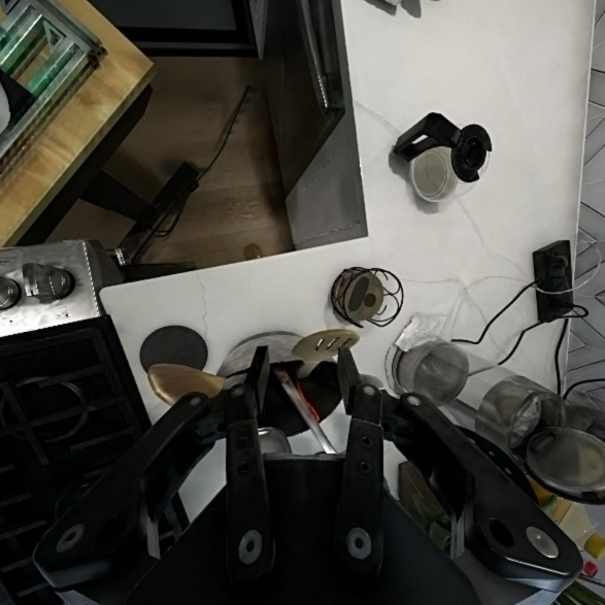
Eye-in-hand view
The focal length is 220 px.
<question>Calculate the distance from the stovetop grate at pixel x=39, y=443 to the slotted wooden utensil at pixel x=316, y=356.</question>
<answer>47.6 cm</answer>
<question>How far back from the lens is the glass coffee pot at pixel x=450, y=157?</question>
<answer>38.2 cm</answer>
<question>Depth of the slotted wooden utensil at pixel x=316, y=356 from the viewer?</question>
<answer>25.6 cm</answer>
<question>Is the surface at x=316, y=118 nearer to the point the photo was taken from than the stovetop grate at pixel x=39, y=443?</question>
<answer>no</answer>
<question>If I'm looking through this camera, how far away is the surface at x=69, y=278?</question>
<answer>35.1 cm</answer>
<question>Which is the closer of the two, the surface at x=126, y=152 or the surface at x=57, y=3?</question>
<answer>the surface at x=57, y=3</answer>
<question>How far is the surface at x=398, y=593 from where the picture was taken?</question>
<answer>5.2 cm</answer>
